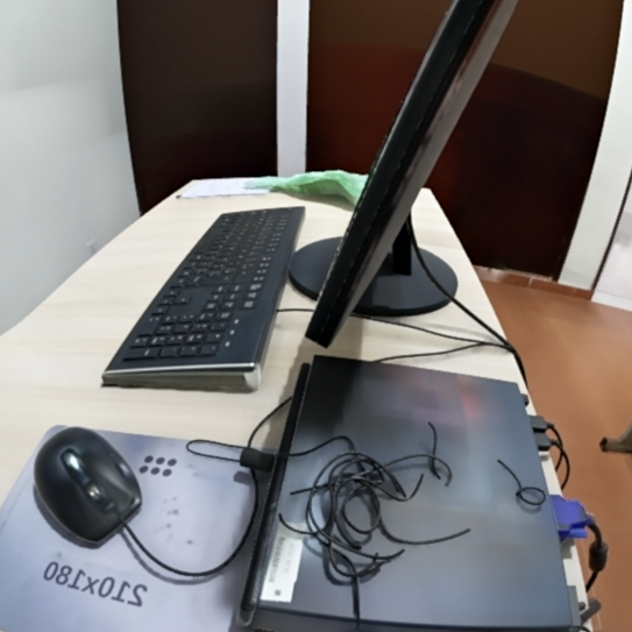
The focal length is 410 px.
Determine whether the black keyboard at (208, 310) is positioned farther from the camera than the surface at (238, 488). yes
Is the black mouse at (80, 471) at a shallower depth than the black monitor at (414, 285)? yes
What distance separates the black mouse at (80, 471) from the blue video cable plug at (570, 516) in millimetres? 325
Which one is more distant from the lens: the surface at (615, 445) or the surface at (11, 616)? surface at (615, 445)
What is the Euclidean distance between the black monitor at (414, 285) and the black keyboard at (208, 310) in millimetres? 234
